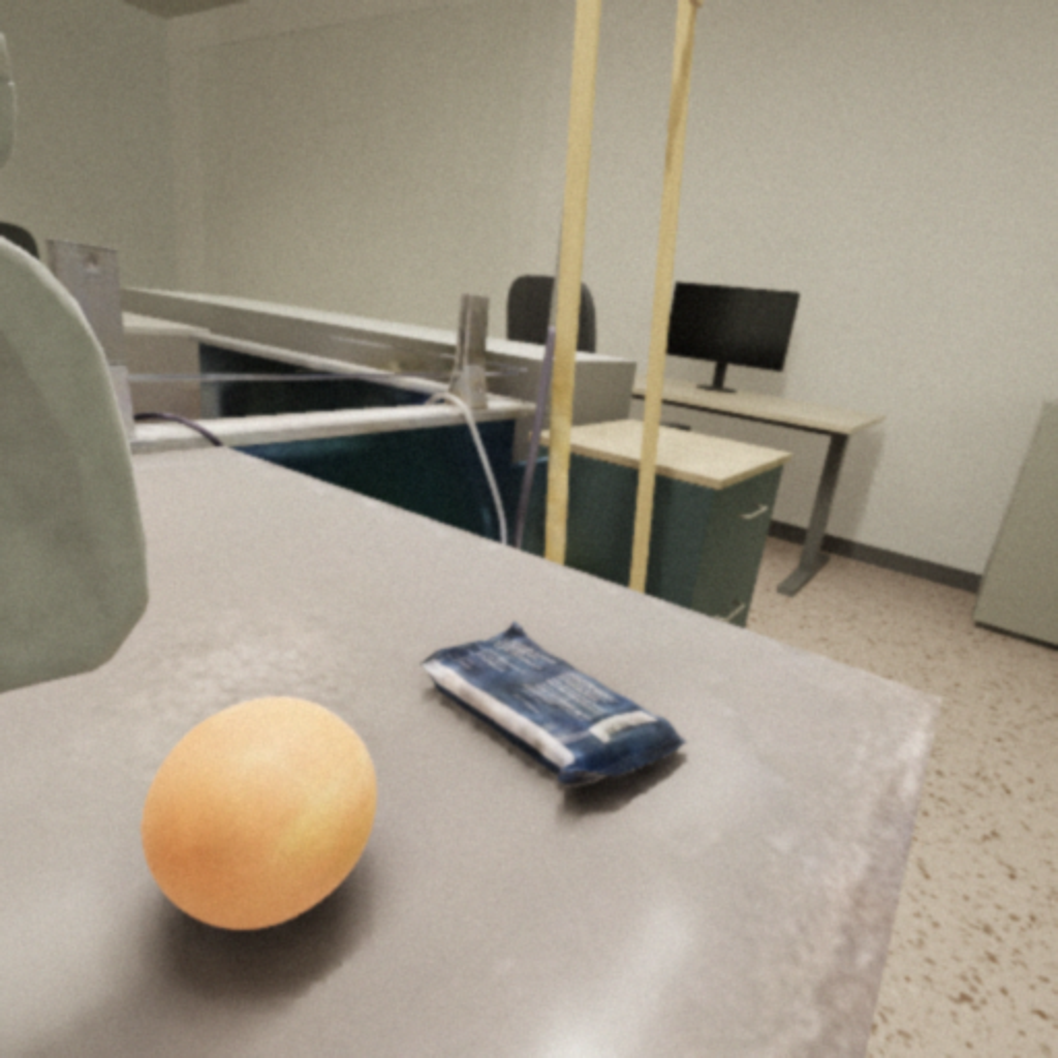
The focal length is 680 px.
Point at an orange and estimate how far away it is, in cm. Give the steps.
Pixel: (234, 813)
Edge pixels: (183, 737), (334, 888)
Size in the image = sqrt((334 - 183)**2 + (888 - 737)**2) = 214 px
Actual size ~ 5.4 cm
Distance from the camera = focal length * actual size / size in the image = 680 * 5.4 / 214 = 17.2 cm
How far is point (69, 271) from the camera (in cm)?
59.3
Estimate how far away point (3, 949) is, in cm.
16.8
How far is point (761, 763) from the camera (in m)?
0.276
